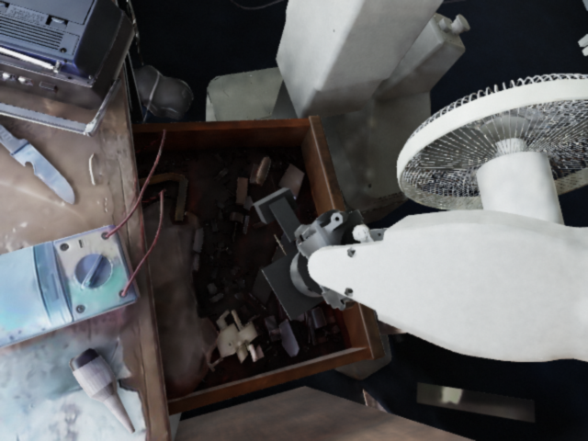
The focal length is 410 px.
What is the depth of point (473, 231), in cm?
25.9
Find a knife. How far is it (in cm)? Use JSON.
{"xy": [16, 145], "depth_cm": 49.2}
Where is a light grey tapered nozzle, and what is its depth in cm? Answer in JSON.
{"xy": [89, 367], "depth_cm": 42.8}
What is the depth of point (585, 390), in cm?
140.4
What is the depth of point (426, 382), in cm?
128.9
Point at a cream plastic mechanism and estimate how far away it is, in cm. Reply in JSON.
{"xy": [232, 343], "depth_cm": 57.4}
